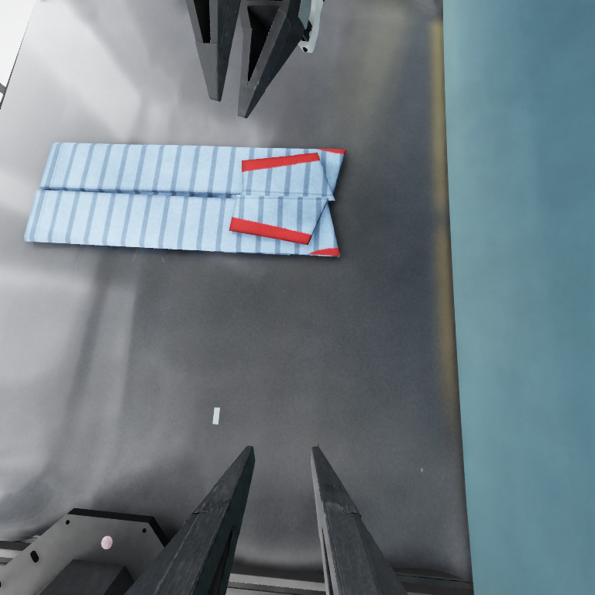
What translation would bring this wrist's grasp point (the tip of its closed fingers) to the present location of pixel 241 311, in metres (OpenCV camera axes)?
(-0.066, -0.058, 0.146)

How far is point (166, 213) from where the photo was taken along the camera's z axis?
0.25 meters

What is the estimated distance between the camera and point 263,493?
0.20 metres

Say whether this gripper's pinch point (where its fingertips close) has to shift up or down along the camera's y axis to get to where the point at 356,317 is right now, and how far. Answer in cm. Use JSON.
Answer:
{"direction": "up", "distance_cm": 5.1}

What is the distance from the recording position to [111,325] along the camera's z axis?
0.778ft

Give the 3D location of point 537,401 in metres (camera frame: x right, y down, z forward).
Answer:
(0.212, 0.092, 0.159)

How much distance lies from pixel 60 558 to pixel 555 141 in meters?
0.61

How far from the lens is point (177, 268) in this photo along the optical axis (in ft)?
0.81

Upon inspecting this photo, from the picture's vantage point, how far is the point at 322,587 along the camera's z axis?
0.18m

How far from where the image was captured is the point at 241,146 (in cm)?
27.0

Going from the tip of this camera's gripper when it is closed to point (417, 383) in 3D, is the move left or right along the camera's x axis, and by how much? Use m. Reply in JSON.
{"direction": "right", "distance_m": 0.154}

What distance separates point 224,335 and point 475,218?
0.34 metres

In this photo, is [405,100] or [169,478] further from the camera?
[405,100]

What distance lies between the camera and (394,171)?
10.25 inches

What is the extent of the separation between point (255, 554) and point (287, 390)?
157mm

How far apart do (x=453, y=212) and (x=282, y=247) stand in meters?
0.23

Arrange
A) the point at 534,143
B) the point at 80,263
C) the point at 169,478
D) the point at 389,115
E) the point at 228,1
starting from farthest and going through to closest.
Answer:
the point at 389,115, the point at 80,263, the point at 169,478, the point at 534,143, the point at 228,1

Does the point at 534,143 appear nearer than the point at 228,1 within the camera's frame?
No

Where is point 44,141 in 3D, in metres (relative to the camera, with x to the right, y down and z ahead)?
(-0.390, -0.241, 0.278)

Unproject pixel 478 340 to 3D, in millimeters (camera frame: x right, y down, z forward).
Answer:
(199, 47, 198)

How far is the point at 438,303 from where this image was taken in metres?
0.23

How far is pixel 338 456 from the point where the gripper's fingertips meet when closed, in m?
0.17

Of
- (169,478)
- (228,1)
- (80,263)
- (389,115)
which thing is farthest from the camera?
(389,115)

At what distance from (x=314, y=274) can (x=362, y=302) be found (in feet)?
0.24

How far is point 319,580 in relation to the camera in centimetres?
17.8

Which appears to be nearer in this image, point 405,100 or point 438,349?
point 438,349

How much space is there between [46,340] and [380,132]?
0.55 m
